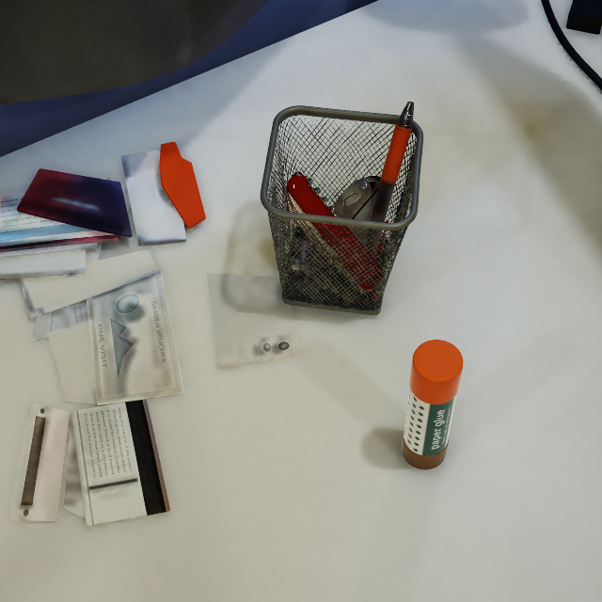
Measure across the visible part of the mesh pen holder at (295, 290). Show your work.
True span ≈ 13.8 cm
Opposite edges: (326, 309), (349, 110)
Span in the image = √((349 - 326)² + (309 - 110)²) = 200 px
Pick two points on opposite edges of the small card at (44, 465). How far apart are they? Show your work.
True span ≈ 2.9 cm
Opposite edges: (18, 461), (62, 468)
Span in the image = √((62 - 18)² + (468 - 461)²) = 45 px
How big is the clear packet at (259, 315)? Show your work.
True span ≈ 5.5 cm
Opposite edges: (212, 321), (292, 312)
Span in the image = √((292 - 212)² + (321 - 312)²) = 81 px
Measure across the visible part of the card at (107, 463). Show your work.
True span ≈ 5.0 cm
Opposite edges: (79, 469), (158, 454)
Span in the image = √((158 - 79)² + (469 - 454)²) = 80 px
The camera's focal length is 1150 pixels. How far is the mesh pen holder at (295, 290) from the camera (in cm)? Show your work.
Distance from the camera = focal length · true span / span in the image = 1150 · 13.8 / 200 = 79.3 cm
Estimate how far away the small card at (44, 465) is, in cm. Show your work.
Distance from the camera = focal length · true span / span in the image = 1150 · 2.9 / 45 = 74.1 cm
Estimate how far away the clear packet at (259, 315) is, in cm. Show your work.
Distance from the camera = focal length · true span / span in the image = 1150 · 5.5 / 81 = 78.1 cm
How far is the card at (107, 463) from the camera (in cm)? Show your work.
Distance from the camera = focal length · true span / span in the image = 1150 · 5.0 / 80 = 71.9 cm
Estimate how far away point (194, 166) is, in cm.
88.0
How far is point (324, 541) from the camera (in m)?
0.69
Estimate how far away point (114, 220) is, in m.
0.83
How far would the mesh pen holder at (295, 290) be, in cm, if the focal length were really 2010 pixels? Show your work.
Distance from the camera = focal length · true span / span in the image = 2010 · 13.8 / 200 = 138.7 cm
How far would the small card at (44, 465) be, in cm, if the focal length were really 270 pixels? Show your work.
Distance from the camera = focal length · true span / span in the image = 270 · 2.9 / 45 = 17.4 cm
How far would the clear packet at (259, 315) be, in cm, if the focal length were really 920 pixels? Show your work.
Distance from the camera = focal length · true span / span in the image = 920 · 5.5 / 81 = 62.5 cm
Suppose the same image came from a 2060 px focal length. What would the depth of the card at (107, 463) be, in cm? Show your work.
Distance from the camera = focal length · true span / span in the image = 2060 · 5.0 / 80 = 128.8 cm
